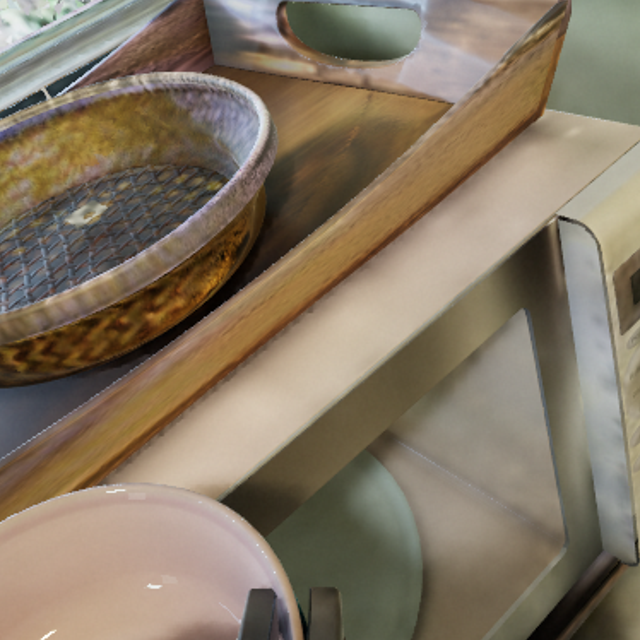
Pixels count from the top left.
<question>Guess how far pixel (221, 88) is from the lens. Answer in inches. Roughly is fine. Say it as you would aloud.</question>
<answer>Twenty inches</answer>
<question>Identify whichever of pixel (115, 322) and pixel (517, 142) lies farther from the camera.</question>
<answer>Pixel (517, 142)</answer>
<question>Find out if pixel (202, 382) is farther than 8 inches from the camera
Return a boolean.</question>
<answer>True</answer>
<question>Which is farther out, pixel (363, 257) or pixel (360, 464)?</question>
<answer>Pixel (360, 464)</answer>
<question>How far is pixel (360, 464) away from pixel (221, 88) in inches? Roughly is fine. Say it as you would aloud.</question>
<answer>Twelve inches</answer>
